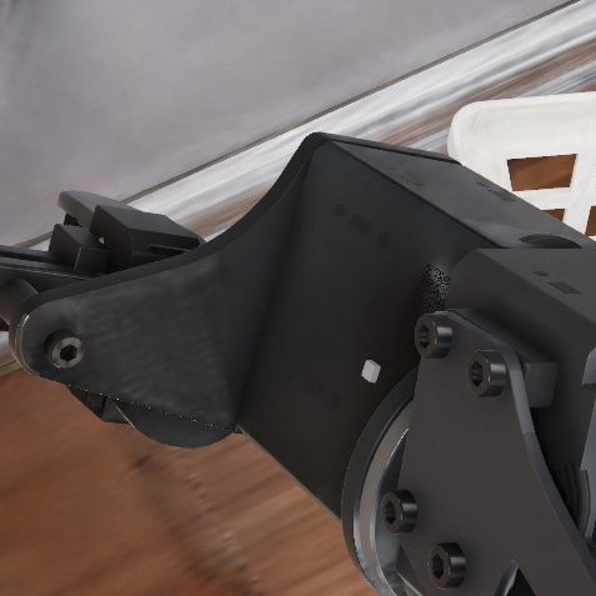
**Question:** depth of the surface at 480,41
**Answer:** 19.2 inches.

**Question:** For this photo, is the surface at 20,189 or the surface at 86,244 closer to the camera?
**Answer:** The surface at 86,244.

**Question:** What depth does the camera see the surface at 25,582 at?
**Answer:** 18.4 inches.

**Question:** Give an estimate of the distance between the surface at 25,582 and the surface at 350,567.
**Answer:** 2.9 inches.

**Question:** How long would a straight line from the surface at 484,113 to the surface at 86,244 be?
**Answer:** 6.5 inches.

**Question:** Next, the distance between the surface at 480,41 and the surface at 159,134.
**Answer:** 3.5 inches.

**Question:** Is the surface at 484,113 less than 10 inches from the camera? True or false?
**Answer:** False.

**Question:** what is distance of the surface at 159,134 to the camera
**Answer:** 17.5 inches.

